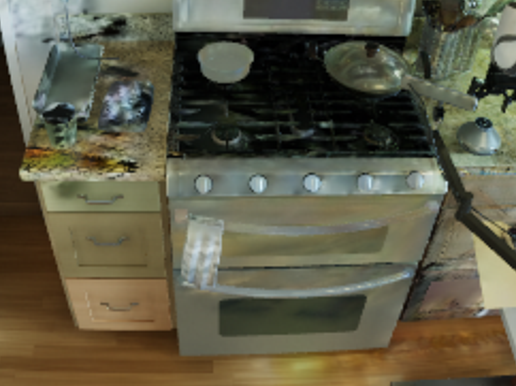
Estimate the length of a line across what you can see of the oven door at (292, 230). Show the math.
True size ≈ 75.3 cm
Edge pixels: (170, 232), (432, 229)
Size in the image = √((432 - 170)² + (232 - 229)²) = 262 px
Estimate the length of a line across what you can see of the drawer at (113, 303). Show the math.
True size ≈ 32.8 cm
Edge pixels: (72, 303), (168, 303)
Size in the image = 168 - 72 = 96 px
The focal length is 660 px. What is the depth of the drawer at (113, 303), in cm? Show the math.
Distance = focal length × true size / size in the image = 660 × 32.8 / 96 = 225.5 cm
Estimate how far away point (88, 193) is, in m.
1.762
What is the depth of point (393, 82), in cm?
188.2
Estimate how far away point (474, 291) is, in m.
2.234
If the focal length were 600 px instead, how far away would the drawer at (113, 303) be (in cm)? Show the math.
Distance = focal length × true size / size in the image = 600 × 32.8 / 96 = 205.0 cm
